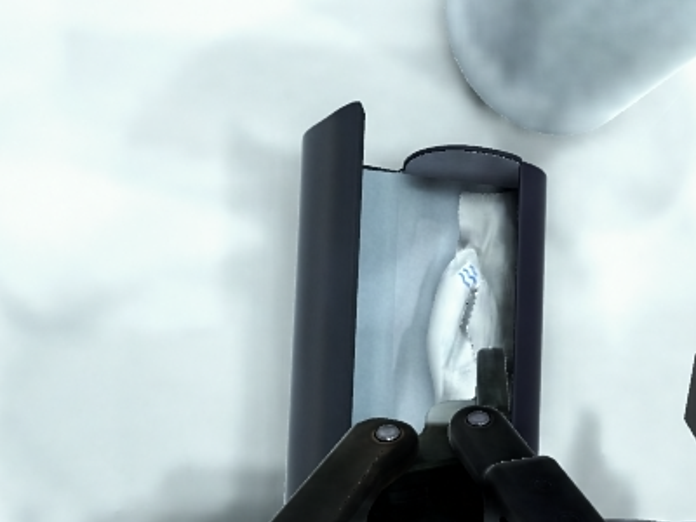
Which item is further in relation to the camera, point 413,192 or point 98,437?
point 413,192

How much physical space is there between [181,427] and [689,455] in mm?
207

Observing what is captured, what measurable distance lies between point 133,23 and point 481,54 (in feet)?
0.394

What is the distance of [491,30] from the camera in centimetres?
20.9

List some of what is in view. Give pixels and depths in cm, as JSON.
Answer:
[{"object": "glasses case", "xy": [378, 240], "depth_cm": 22.7}]

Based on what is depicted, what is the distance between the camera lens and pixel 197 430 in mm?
214

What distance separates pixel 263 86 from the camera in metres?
0.235

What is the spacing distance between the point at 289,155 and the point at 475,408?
14.0 centimetres

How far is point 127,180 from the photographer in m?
0.225

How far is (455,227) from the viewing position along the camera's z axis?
0.232 metres

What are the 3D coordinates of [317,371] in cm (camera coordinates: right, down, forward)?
(-0.8, 3.3, 17.5)

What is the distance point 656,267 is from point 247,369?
0.174 metres

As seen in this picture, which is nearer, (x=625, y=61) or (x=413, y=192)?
(x=625, y=61)

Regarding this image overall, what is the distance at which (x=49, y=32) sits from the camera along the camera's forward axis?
0.756ft

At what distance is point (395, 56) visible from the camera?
0.242 metres

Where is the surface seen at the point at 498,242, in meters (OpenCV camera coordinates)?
(0.060, -0.007, 0.230)

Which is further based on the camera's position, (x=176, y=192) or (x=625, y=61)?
(x=176, y=192)

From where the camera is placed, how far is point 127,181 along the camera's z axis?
0.225m
